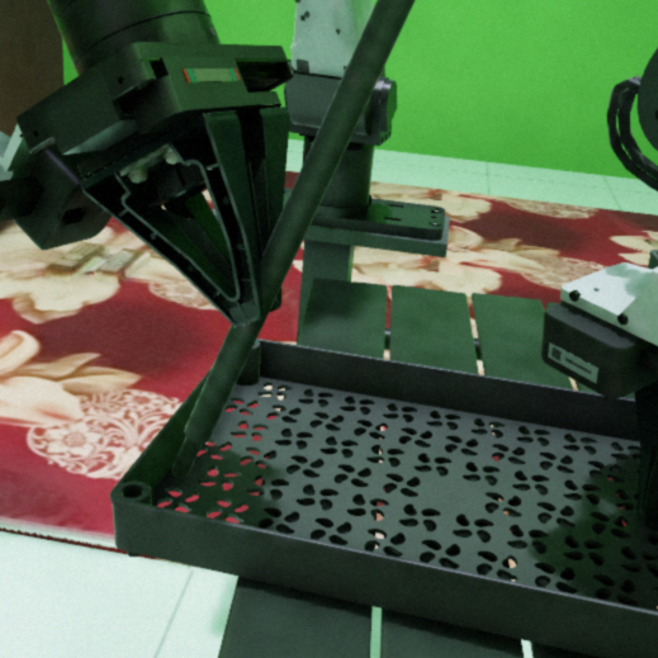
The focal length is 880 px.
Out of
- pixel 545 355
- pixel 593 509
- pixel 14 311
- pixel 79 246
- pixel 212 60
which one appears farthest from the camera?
pixel 79 246

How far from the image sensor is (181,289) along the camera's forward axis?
73.24 inches

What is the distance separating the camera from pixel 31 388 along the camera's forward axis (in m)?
1.442

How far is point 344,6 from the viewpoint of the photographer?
2.086ft

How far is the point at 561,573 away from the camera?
384 mm

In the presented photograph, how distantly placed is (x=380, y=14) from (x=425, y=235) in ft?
1.539

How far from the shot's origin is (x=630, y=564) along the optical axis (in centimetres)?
39.3

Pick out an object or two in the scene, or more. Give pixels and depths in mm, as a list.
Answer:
- long black rod (288, 231): 328 mm

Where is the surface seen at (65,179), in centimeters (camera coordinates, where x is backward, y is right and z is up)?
(-36.7, -11.1, 6.3)

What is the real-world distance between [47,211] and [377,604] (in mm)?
215

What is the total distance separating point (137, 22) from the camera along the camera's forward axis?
12.37 inches

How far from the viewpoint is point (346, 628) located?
0.352m

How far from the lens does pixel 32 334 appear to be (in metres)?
1.617

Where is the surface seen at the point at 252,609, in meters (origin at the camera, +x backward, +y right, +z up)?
(-0.357, -0.031, -0.113)

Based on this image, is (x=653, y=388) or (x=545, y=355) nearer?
(x=545, y=355)

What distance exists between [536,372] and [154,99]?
0.351m

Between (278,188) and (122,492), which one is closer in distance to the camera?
(278,188)

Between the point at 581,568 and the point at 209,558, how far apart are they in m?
0.160
